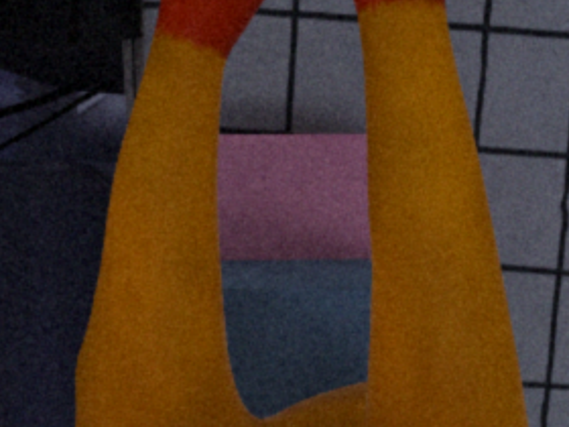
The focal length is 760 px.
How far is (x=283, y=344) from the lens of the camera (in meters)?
0.172

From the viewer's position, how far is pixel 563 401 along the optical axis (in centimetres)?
30.3

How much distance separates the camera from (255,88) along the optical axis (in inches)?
12.14

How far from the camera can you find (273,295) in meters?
0.172

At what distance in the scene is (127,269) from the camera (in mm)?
103

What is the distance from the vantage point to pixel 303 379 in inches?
6.78

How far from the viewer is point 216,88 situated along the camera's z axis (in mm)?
102

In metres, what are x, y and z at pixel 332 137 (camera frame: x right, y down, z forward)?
(0.016, -0.024, 0.239)

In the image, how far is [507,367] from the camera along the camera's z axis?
85 millimetres

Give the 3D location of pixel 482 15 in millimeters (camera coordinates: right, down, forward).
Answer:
(79, -78, 300)

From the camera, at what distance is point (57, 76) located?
1.837 ft
